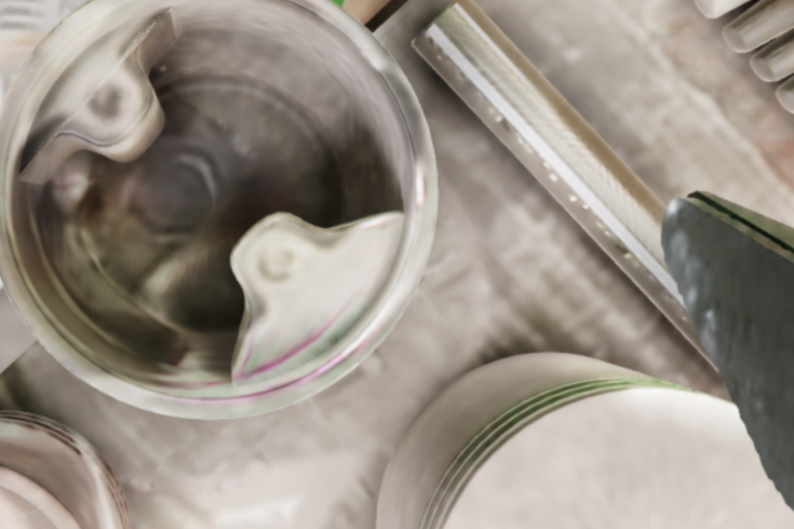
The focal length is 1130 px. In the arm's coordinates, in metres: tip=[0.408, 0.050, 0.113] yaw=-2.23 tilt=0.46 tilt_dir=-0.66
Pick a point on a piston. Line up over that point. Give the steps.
Piston: pixel (205, 136)
Where the gripper would land: (260, 200)
Offset right in the picture ~ -0.013 m
Offset up in the picture ~ 0.013 m
Picture right, in the arm's axes = (cos(yaw), sin(yaw)) = (cos(-2.23), sin(-2.23)) = (-0.612, -0.790)
Picture up, in the arm's axes = (-sin(yaw), cos(yaw)) = (0.790, -0.612)
Move = offset right * picture right + offset up * picture up = -0.013 * (-0.612, -0.790) + 0.013 * (0.790, -0.612) = (0.018, 0.002) m
Goal = tip + move = (0.408, 0.050) + (0.018, 0.002) = (0.426, 0.052) m
Distance to move = sqrt(0.018**2 + 0.002**2) = 0.018 m
Lined up before the move (within 0.02 m)? 0.018 < 0.02, so yes
